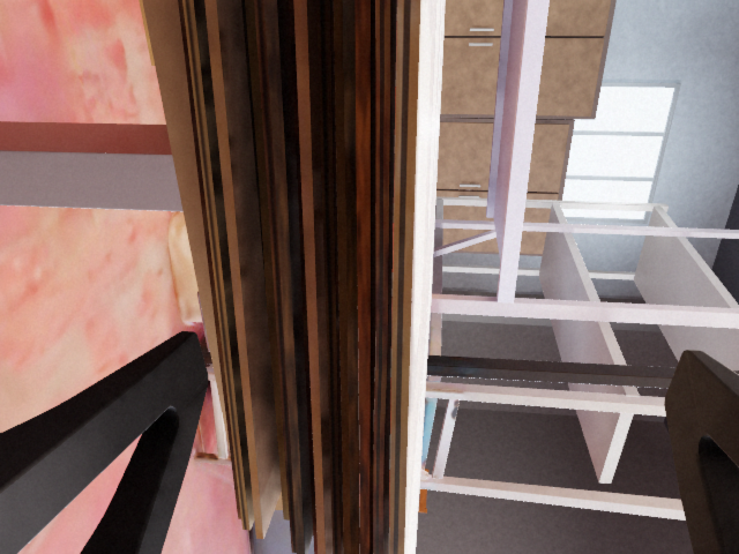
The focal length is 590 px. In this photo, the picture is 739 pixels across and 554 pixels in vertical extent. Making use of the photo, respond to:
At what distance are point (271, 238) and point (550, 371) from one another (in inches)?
67.57

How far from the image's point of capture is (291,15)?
5.09 inches

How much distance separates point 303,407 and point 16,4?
1304mm

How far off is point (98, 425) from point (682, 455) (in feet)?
0.313

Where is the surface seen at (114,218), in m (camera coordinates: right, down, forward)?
(-0.654, -0.150, 1.526)

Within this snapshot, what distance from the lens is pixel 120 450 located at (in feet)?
0.299

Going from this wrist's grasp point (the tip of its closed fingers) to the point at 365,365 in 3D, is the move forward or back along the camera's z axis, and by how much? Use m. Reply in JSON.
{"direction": "forward", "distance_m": 0.022}

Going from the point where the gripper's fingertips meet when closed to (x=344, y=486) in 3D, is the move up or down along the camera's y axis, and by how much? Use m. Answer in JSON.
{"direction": "down", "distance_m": 0.044}

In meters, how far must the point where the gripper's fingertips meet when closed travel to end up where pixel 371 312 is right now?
0.022

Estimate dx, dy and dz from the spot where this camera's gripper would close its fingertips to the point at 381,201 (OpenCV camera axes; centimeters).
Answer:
(-0.8, -3.2, 0.5)

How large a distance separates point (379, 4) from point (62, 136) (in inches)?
19.66

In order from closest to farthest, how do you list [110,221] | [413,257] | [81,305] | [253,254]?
[413,257] → [253,254] → [81,305] → [110,221]

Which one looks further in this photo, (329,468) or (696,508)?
(329,468)

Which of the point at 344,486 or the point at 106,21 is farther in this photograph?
the point at 106,21

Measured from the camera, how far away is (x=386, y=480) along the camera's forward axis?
15.2 centimetres

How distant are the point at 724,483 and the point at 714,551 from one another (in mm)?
11

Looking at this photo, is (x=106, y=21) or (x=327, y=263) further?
(x=106, y=21)

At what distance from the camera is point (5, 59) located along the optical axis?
3.668 ft

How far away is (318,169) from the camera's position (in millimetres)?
136

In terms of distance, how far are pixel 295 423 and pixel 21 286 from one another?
123.0 cm

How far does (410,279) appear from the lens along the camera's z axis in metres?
0.080

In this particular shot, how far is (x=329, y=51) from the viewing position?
128 mm

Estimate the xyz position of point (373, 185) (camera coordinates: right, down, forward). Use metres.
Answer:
(0.001, -0.019, 0.122)

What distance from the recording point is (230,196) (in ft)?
0.504

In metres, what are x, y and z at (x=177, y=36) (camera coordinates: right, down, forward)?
(-0.059, -0.074, 0.184)

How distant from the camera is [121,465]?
161.8 cm

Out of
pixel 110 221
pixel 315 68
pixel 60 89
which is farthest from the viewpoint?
pixel 110 221
